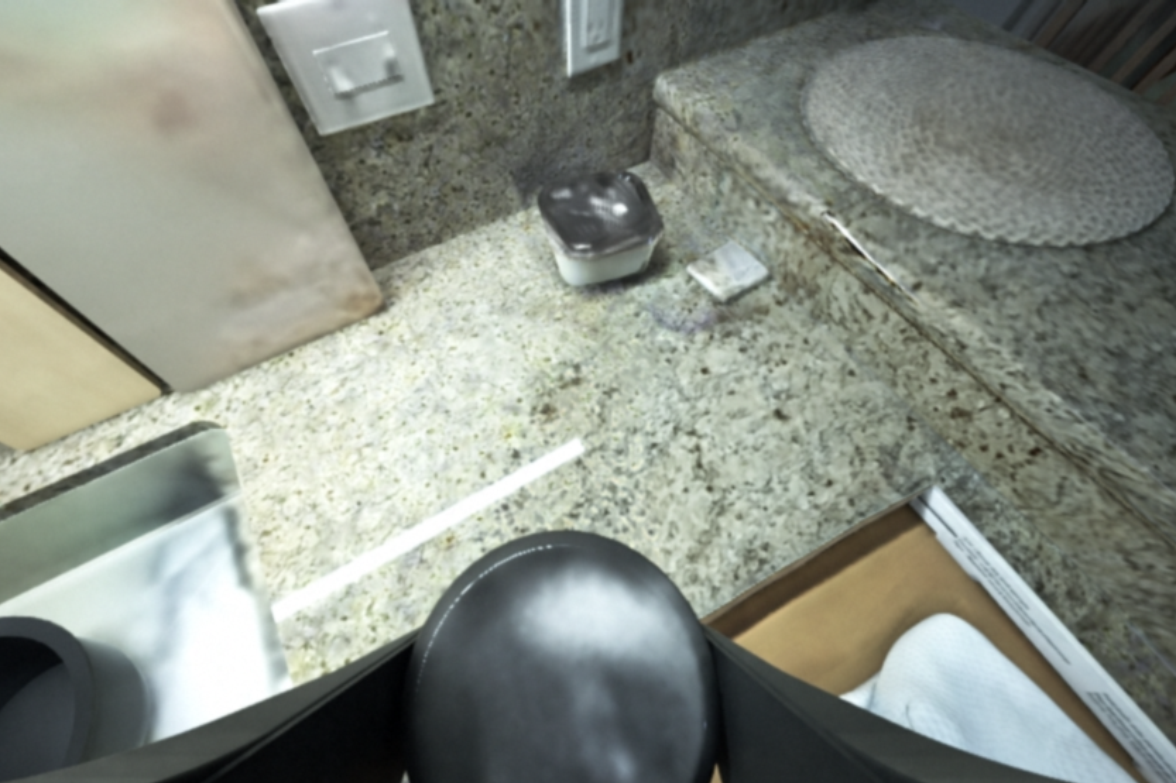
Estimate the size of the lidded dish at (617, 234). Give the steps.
Real size ≈ 13.5 cm
Edges: (547, 236), (660, 215)
Size in pixels = √((660 − 547)² + (236 − 215)²) = 115 px
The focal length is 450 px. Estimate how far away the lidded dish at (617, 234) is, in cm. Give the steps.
Distance = focal length × real size ÷ size in pixels = 450 × 13.5 ÷ 115 = 52.8 cm
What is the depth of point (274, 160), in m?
0.393
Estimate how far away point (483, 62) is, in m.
0.461
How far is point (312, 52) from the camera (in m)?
0.380
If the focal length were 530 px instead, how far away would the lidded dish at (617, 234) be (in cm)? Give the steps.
Distance = focal length × real size ÷ size in pixels = 530 × 13.5 ÷ 115 = 62.2 cm
